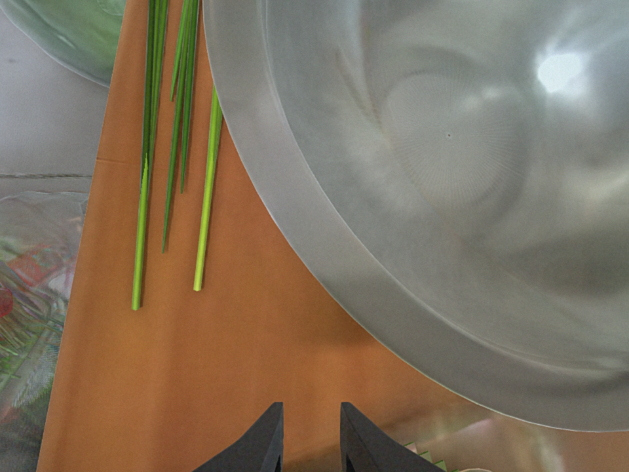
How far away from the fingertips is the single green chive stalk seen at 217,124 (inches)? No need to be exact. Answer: 7 in
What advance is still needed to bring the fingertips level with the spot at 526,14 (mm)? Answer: 213 mm
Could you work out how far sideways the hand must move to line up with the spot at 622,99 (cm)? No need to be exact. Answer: 24 cm right
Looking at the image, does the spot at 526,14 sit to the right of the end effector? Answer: yes
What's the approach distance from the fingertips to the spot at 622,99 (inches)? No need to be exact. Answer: 7 in
